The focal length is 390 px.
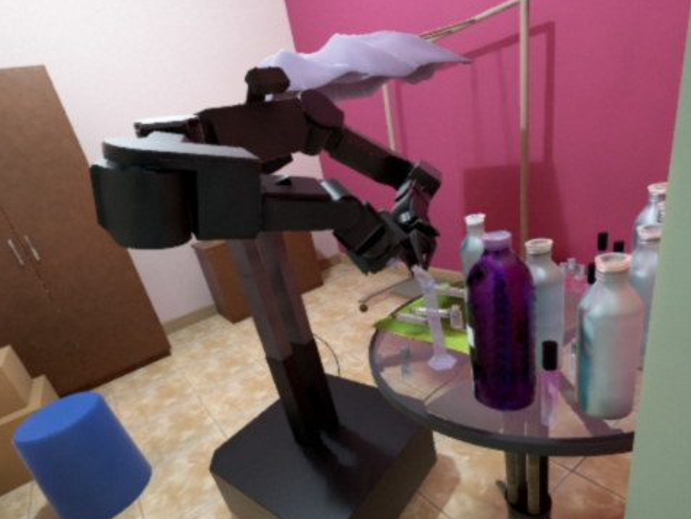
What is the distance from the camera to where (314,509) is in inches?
37.65

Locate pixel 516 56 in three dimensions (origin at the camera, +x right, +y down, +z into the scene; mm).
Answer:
(846, -968, 2134)

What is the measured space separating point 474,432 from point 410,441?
0.704 meters

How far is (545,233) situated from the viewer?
224.0 centimetres

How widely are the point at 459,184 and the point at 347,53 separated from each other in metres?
1.296

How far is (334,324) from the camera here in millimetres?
2672

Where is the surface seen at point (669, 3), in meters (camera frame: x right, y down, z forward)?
(1.197, -0.912, 1.637)

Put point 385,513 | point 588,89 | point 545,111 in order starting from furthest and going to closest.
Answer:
point 545,111, point 588,89, point 385,513

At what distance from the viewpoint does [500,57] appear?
2202 millimetres

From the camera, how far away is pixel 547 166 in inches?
84.41

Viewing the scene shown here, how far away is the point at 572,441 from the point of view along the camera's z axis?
0.469m

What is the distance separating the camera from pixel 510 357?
1.691ft

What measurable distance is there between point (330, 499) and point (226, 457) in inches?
17.62

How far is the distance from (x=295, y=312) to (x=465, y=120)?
6.062ft

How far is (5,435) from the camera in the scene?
5.255 feet

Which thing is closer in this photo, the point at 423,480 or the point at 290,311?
the point at 290,311

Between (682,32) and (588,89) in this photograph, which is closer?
(682,32)
